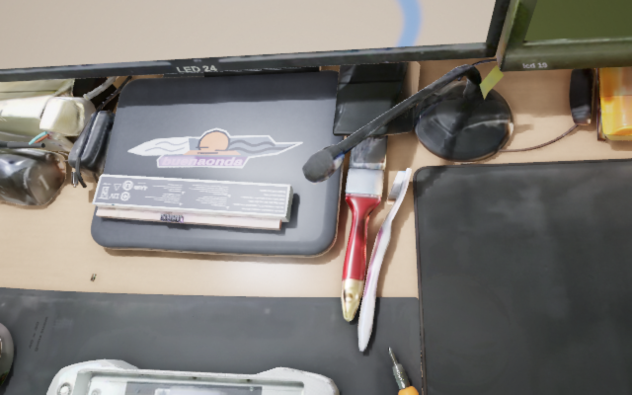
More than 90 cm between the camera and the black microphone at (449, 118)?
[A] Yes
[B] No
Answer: [B] No
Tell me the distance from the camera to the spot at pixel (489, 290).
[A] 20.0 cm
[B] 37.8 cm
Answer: [B] 37.8 cm
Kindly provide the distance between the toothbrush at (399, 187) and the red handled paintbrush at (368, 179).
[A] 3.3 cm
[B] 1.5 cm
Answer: [A] 3.3 cm
